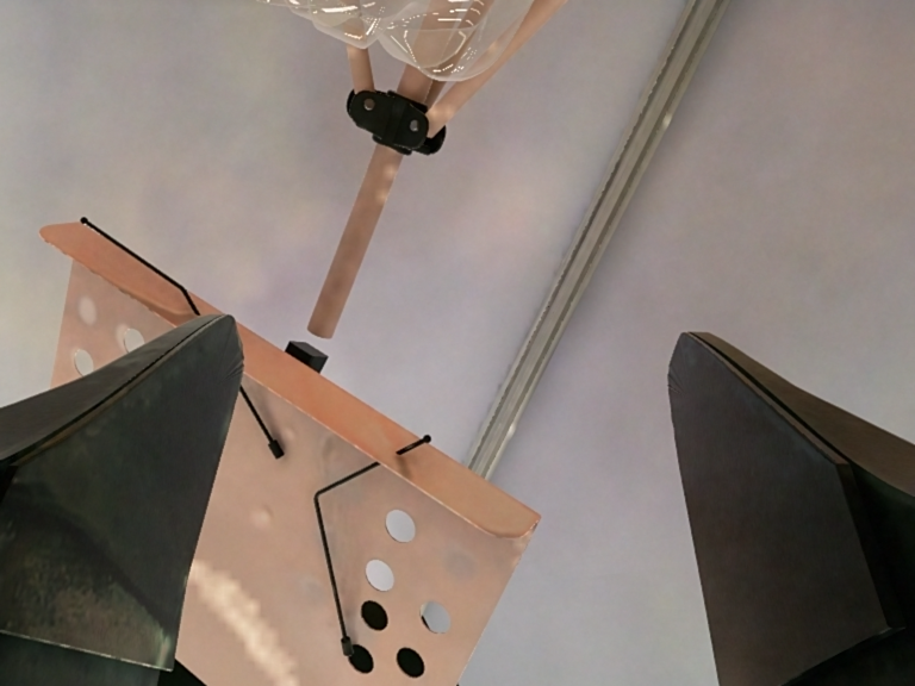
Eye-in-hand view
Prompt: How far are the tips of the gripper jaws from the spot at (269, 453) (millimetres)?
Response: 399 millimetres.

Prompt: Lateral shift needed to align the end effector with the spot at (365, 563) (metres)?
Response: Left 0.063 metres.

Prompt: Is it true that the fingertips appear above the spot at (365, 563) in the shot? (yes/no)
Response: Yes.

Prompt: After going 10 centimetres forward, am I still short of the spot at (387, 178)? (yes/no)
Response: Yes.

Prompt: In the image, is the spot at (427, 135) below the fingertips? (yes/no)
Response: No.

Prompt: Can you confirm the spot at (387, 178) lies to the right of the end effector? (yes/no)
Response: No.

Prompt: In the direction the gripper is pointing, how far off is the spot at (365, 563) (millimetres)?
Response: 60 millimetres.

